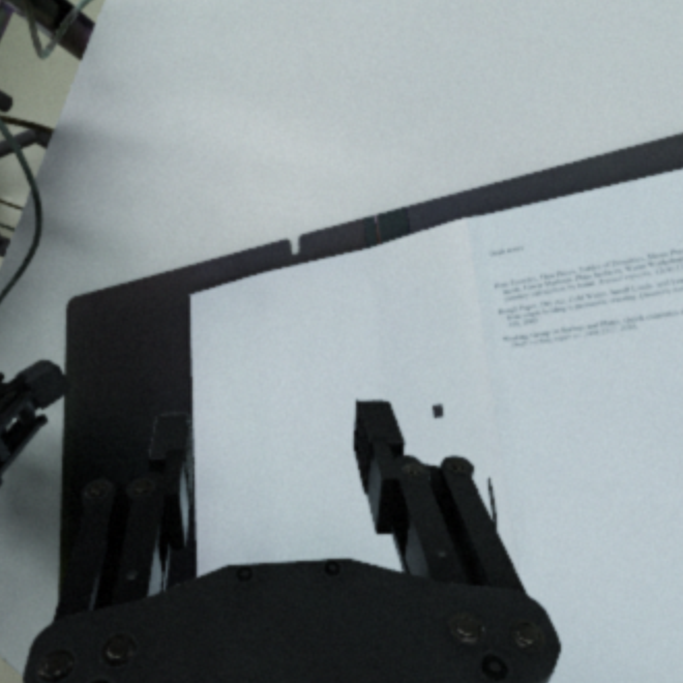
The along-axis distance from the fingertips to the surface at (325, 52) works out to 31.7 centimeters.
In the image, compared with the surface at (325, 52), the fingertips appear lower.
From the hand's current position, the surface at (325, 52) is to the right.
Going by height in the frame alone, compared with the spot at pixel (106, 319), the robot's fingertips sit lower.
